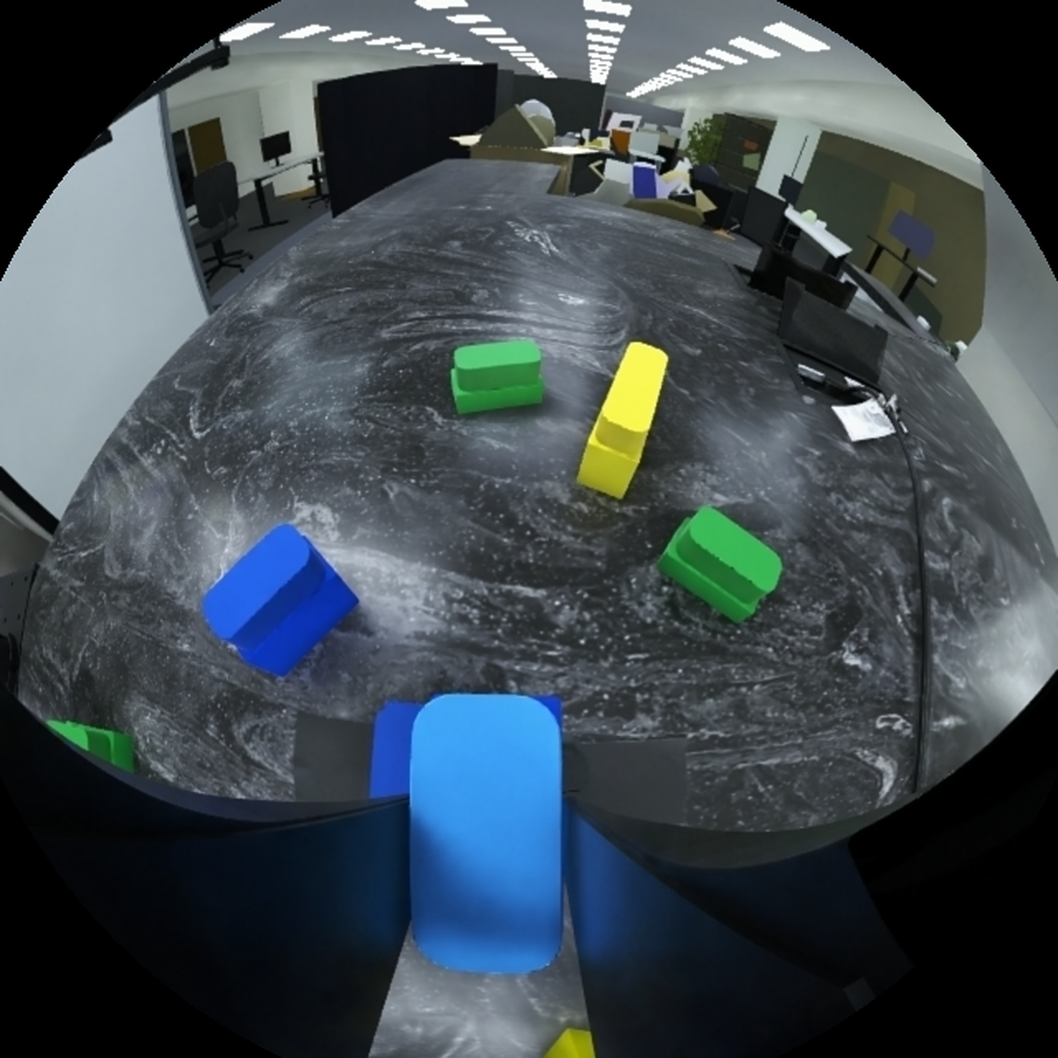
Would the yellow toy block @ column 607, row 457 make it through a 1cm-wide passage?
No.
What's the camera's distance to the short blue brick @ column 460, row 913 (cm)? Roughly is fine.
5cm.
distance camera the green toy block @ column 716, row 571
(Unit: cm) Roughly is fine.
20cm.
